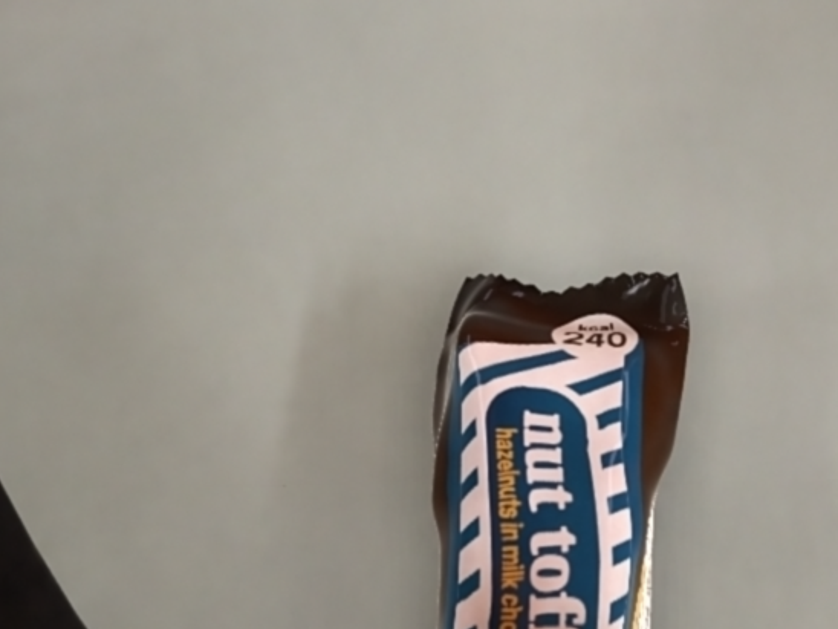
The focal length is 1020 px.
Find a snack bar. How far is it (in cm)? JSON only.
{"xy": [525, 412], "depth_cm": 12.8}
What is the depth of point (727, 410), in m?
0.180
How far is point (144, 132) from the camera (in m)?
0.207
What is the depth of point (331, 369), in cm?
18.3
